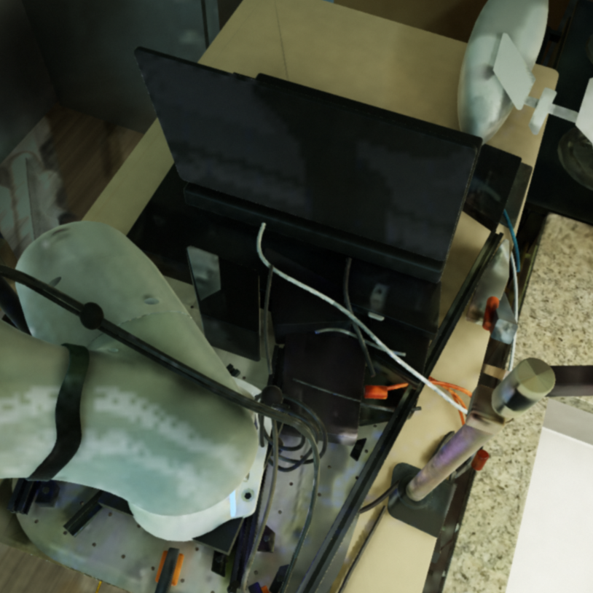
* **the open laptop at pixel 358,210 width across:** 39.9 cm
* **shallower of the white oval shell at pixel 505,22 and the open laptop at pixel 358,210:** The open laptop
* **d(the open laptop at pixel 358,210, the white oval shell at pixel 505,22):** 66.0 cm
